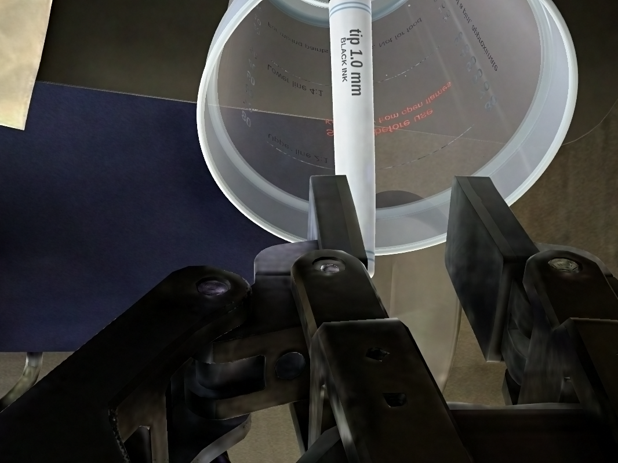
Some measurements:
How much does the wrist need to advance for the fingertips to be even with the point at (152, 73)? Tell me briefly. The point at (152, 73): 15.8 cm.
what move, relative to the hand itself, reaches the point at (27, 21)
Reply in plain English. To get to the point at (27, 21): 11.1 cm to the left, 0.7 cm up and 14.5 cm forward.
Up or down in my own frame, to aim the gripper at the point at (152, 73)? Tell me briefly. You'd move down.
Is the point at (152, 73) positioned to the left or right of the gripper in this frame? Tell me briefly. Pretty sure it's left.
